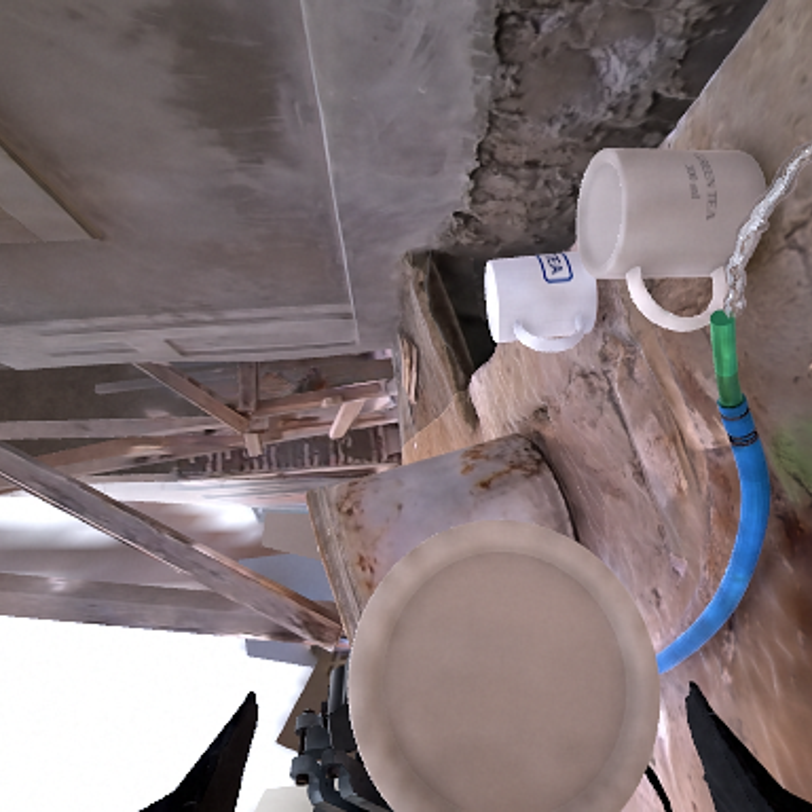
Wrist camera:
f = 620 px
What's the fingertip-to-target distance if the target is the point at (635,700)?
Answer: Estimated at 1.9 inches.
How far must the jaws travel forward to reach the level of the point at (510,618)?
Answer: Close to 0.9 inches.
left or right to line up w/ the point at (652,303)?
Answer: I'm going with right.
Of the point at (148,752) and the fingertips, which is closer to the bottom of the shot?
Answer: The point at (148,752) is closer to the bottom edge than the fingertips.
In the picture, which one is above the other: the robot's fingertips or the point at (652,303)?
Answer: In the picture, the point at (652,303) is above the robot's fingertips.
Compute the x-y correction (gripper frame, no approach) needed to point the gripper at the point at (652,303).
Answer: Shift 4.9 inches right and 1.0 inches up.
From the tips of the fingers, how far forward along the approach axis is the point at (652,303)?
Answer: 11.0 inches forward.
